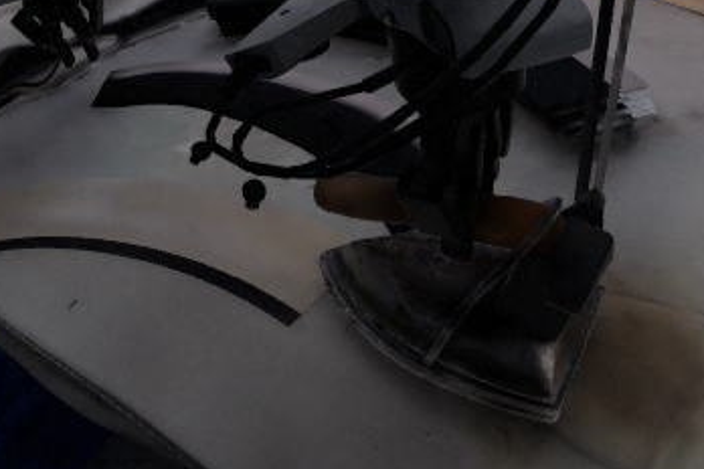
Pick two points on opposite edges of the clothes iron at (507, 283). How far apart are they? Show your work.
True size: about 18.8 cm
Opposite edges: (371, 238), (598, 314)
Apparent size = sqrt((598 - 371)^2 + (314 - 238)^2) = 239 px
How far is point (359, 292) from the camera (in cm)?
52.4
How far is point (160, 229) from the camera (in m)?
0.678
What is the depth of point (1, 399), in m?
1.198
